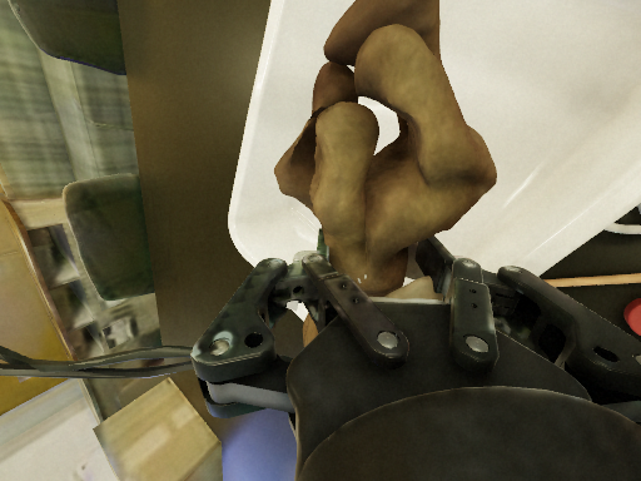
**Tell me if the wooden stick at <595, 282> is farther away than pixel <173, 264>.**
No.

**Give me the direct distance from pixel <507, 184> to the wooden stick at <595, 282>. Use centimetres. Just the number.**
10.6

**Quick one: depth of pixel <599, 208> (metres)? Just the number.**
0.130

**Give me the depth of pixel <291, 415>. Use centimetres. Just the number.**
7.4

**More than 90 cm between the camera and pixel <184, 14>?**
No.

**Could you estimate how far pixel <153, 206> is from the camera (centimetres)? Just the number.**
69.0

